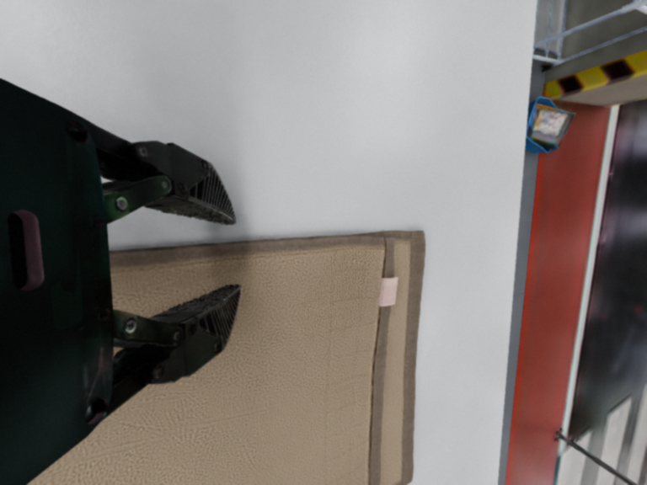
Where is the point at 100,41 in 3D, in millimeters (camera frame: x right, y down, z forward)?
(-134, -121, 159)

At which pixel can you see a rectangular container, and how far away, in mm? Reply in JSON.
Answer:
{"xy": [539, 137], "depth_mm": 1498}

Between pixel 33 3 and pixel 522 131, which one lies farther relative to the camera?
pixel 522 131

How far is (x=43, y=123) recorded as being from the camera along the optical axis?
0.058 metres

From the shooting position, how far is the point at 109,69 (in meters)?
0.162

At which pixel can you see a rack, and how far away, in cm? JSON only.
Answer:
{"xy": [553, 38], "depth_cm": 117.7}

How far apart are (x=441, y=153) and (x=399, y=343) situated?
0.211 metres

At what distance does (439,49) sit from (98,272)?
1.050 feet

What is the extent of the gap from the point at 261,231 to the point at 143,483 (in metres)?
0.214

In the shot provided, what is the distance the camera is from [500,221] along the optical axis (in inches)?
13.25

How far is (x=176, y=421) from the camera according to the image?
0.206 metres

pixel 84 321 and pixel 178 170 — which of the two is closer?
pixel 84 321

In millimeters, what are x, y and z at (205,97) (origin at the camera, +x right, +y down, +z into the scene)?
(-83, -102, 185)

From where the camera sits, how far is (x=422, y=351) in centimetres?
31.8

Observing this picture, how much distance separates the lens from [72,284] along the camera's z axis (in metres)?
0.061

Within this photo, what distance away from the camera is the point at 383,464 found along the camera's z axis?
31.7 centimetres

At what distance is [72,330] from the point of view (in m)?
0.061

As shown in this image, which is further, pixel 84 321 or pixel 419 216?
pixel 419 216

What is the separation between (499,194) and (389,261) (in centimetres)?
18.3
